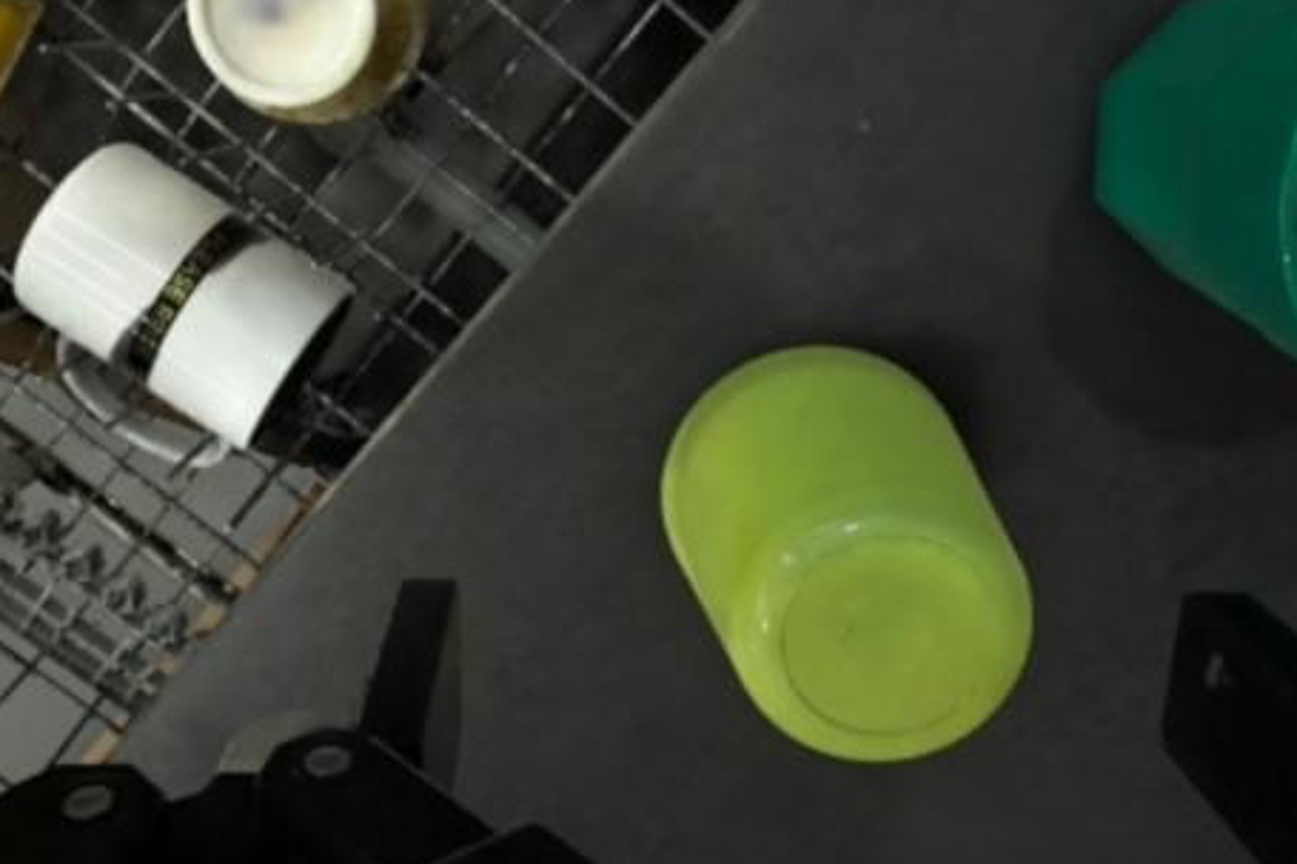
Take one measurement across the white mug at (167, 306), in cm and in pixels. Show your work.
Physical span: about 13.7 cm
Edges: (37, 219), (298, 393)
Span in pixels = sqrt((298 - 37)^2 + (393 - 219)^2) = 314 px
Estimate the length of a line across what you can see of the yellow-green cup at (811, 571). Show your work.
Physical span: about 6.1 cm
Edges: (712, 621), (983, 486)
Span in pixels = sqrt((983 - 712)^2 + (621 - 486)^2) = 303 px
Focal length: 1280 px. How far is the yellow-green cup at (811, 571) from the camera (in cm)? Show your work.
Depth = focal length * physical span / span in pixels = 1280 * 6.1 / 303 = 25.8 cm
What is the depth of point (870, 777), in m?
0.34
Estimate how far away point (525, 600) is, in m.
0.34
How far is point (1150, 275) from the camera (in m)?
0.31
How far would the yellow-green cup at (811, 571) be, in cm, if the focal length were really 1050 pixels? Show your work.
Depth = focal length * physical span / span in pixels = 1050 * 6.1 / 303 = 21.1 cm
